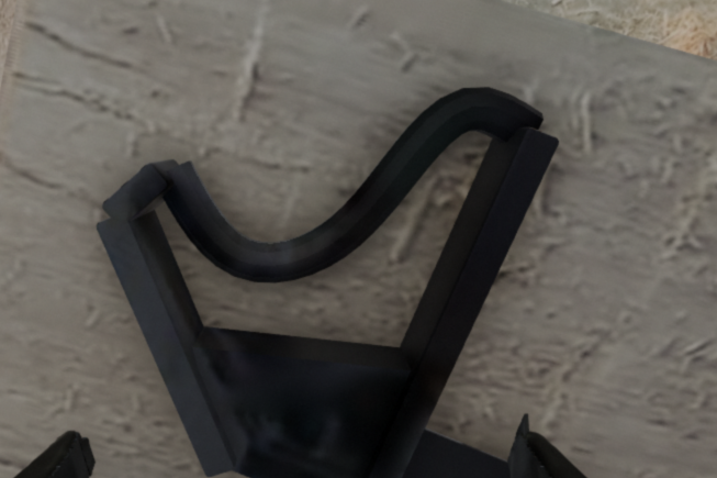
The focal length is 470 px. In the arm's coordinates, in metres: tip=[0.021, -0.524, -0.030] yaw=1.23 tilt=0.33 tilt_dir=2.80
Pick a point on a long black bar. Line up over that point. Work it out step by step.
Long black bar: pixel (371, 448)
Where the gripper would land: (301, 410)
Error right in the image: about 0.017 m
Error up in the image: about -0.010 m
Image right, in the arm's axes = (cos(yaw), sin(yaw)) = (cos(1.23), sin(1.23)) = (0.334, 0.942)
Image up, in the arm's axes = (-sin(yaw), cos(yaw)) = (-0.942, 0.334)
Move = error right * image right + error up * image up = 0.017 * (0.334, 0.942) + (-0.010) * (-0.942, 0.334) = (0.015, 0.013) m
Goal = tip + move = (0.021, -0.524) + (0.015, 0.013) = (0.036, -0.511) m
Distance to move = sqrt(0.015^2 + 0.013^2) = 0.01985 m
Lined up before the move (within 0.02 m)? 0.01985 < 0.02, so yes
